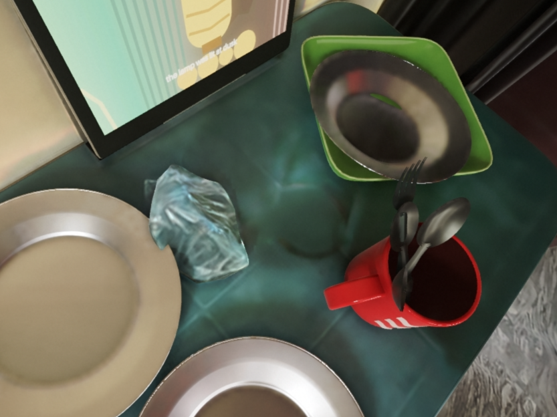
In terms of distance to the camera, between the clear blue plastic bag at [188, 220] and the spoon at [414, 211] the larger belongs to the clear blue plastic bag.
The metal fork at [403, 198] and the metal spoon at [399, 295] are eight centimetres apart.
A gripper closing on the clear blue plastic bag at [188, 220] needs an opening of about nine centimetres.
